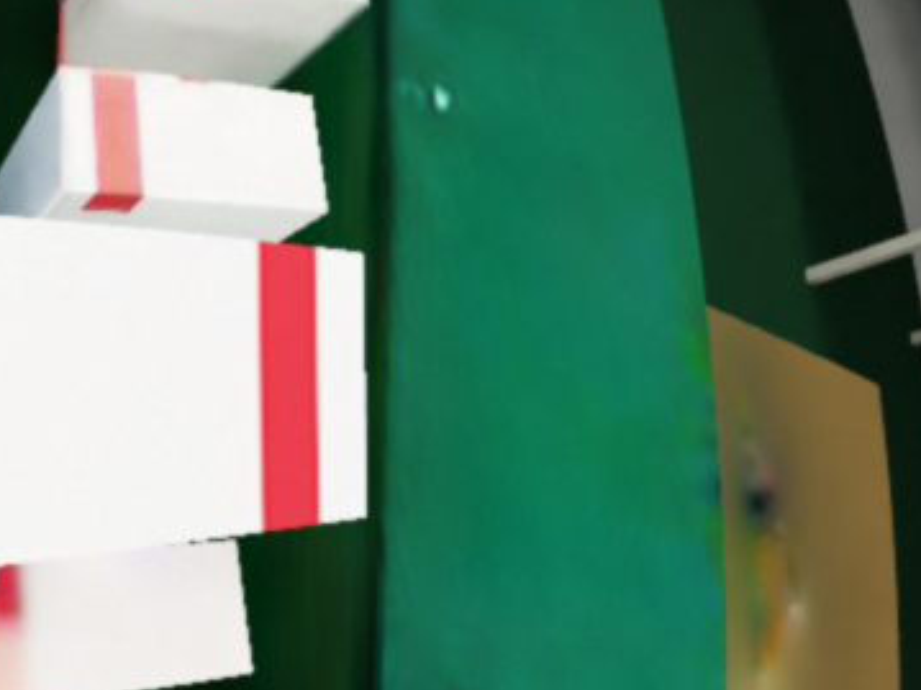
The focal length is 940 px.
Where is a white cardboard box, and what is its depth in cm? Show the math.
Position in the image: (168, 429)
Edge pixels: (32, 218), (37, 561)
Size in pixels = √((37 - 32)² + (561 - 218)²) = 343 px
Real size ≈ 6.2 cm
Distance = focal length × real size / size in pixels = 940 × 6.2 / 343 = 17.0 cm
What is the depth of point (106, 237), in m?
0.17
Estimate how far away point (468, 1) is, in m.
0.74
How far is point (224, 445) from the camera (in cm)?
19.1
